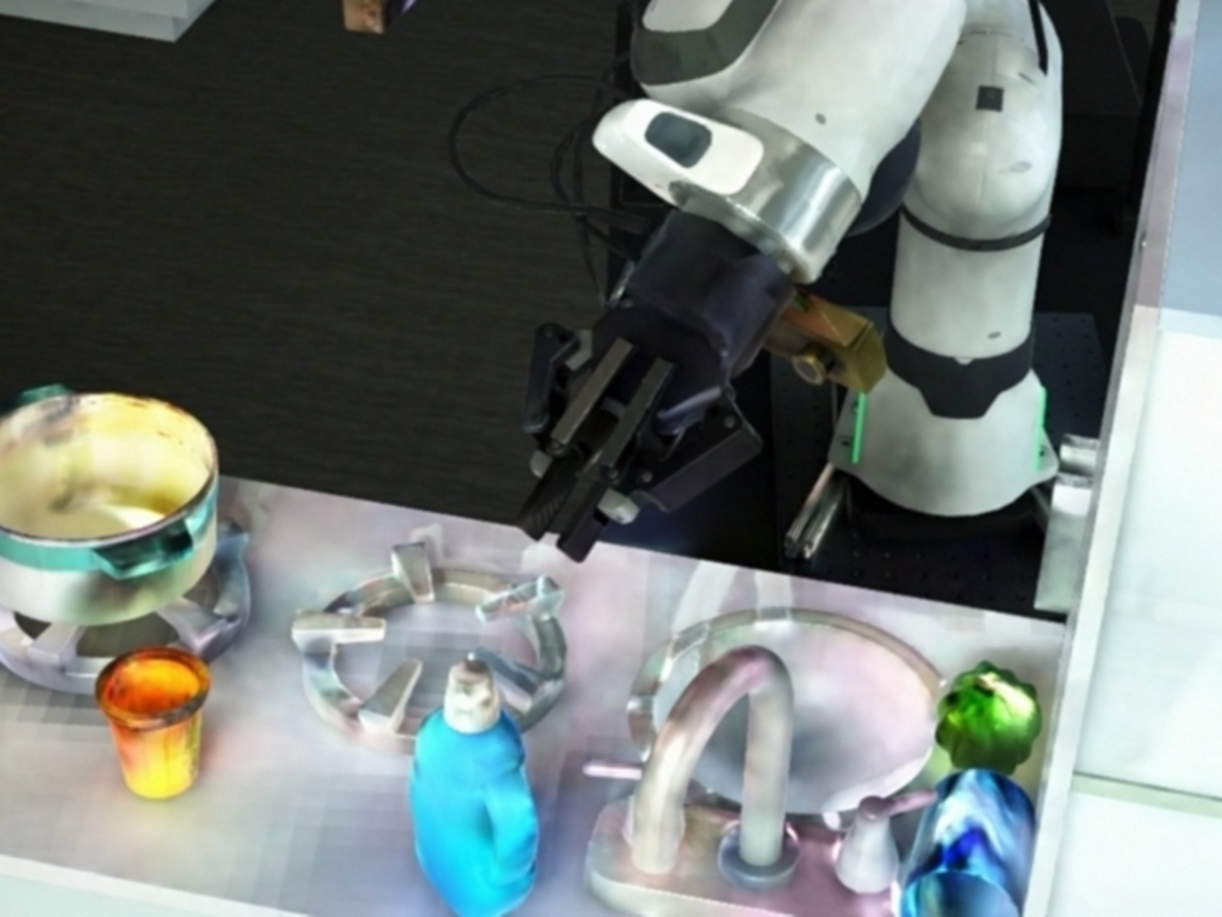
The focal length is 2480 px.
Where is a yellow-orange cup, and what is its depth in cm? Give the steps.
Pixel: (156, 752)
Edges: (136, 792), (158, 646)
Size in the image = √((158 - 136)² + (792 - 646)²) = 148 px
Real size ≈ 6.9 cm
Distance = focal length · real size / size in the image = 2480 · 6.9 / 148 = 115.6 cm
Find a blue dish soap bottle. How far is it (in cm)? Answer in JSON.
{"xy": [486, 802], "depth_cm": 106.2}
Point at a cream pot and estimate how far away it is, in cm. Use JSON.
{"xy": [91, 516], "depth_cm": 128.7}
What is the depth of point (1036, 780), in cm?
121.4
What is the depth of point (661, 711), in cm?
125.9
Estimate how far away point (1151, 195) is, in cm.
92.8
